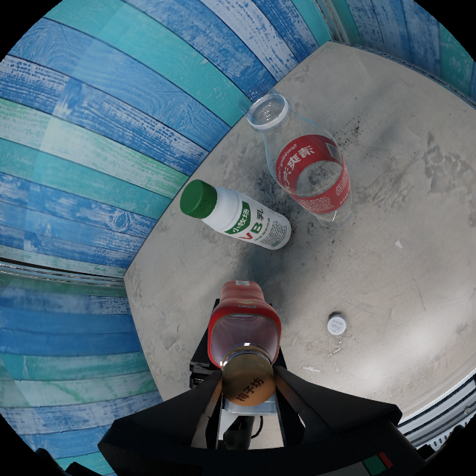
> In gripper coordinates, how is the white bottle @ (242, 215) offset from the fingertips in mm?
left: 0mm; up: 114mm; forward: 133mm
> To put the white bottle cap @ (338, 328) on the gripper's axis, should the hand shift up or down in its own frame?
down
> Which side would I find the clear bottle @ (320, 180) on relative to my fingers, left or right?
right
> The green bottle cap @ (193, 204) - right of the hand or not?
no
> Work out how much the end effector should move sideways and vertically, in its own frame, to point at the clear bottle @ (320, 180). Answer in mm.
right: 60mm; up: 129mm
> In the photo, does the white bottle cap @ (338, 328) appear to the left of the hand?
no
